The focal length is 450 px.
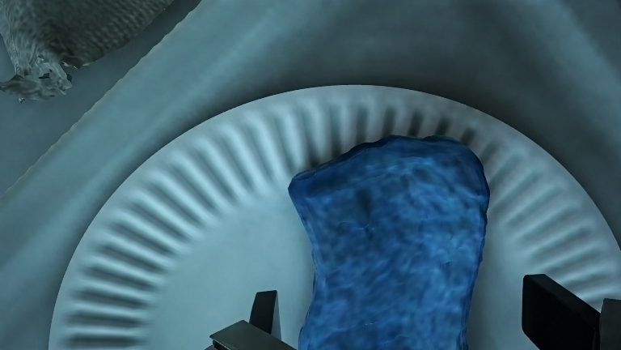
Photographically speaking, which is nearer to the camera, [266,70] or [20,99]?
[266,70]

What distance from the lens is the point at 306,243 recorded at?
0.565 ft

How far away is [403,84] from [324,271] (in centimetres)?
7.3

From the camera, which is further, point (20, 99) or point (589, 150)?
point (20, 99)

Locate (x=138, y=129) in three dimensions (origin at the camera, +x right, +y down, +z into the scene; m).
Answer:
(-0.061, -0.016, 0.159)

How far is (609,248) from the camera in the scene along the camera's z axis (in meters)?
0.168

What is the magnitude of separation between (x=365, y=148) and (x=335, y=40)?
4.1 centimetres

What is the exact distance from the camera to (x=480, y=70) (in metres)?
0.164

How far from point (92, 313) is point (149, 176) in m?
0.058

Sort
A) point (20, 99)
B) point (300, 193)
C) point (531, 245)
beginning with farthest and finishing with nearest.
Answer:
point (20, 99) → point (531, 245) → point (300, 193)

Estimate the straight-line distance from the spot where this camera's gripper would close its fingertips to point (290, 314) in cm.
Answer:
4.2

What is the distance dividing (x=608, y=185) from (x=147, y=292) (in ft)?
0.597

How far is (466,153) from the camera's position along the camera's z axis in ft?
0.473

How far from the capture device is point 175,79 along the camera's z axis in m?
0.156

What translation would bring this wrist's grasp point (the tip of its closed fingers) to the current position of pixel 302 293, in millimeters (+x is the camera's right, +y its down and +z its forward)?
(-34, 3, 10)

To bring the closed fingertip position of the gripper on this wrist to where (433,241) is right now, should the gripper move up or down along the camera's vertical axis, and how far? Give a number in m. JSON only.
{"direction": "up", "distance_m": 0.021}

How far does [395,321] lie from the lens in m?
0.163

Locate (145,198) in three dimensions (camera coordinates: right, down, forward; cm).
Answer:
(-5.8, 0.8, 15.9)

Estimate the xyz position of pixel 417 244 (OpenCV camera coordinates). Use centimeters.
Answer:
(3.7, 2.4, 15.4)

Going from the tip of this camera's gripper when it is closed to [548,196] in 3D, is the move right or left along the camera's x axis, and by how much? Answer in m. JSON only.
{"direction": "right", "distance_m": 0.057}

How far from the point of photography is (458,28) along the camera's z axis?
6.36 inches

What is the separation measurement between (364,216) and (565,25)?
0.100 meters

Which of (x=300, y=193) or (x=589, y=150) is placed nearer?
(x=300, y=193)

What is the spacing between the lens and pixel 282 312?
0.177m

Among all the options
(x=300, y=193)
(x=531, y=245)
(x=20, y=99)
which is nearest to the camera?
(x=300, y=193)

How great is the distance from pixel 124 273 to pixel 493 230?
0.461ft

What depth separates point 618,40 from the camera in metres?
0.159
